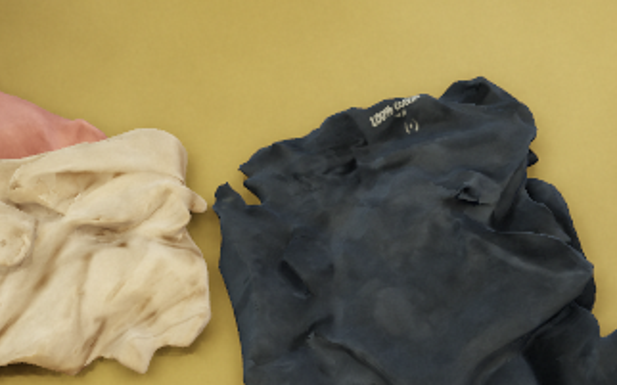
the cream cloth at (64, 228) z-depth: 26 inches
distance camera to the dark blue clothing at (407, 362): 23 inches
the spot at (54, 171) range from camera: 27 inches
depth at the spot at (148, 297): 25 inches
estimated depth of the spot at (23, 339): 24 inches
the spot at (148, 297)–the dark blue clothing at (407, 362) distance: 6 inches
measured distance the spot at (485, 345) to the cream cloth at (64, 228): 10 inches
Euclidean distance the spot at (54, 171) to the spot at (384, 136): 8 inches
